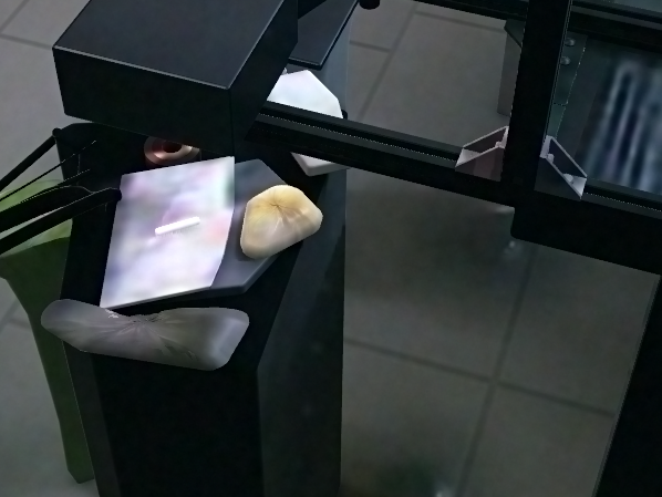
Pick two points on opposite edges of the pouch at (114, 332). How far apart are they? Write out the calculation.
Real size ~ 13.6 cm
Opposite edges: (45, 329), (239, 340)
Size in the image = sqrt((239 - 45)**2 + (340 - 329)**2) = 194 px
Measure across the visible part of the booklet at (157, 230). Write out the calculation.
Real size ~ 8.6 cm
Opposite edges: (114, 223), (226, 242)
Size in the image = sqrt((226 - 114)**2 + (242 - 223)**2) = 114 px
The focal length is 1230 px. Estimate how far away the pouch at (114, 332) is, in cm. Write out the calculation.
Depth = focal length * real size / size in the image = 1230 * 13.6 / 194 = 86.2 cm
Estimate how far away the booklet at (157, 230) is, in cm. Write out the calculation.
Depth = focal length * real size / size in the image = 1230 * 8.6 / 114 = 92.8 cm
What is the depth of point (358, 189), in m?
1.79
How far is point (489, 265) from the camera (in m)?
1.69
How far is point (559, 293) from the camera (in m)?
1.65
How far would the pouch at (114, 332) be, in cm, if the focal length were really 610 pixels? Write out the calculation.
Depth = focal length * real size / size in the image = 610 * 13.6 / 194 = 42.8 cm
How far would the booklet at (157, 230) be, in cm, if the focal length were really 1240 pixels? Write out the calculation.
Depth = focal length * real size / size in the image = 1240 * 8.6 / 114 = 93.5 cm
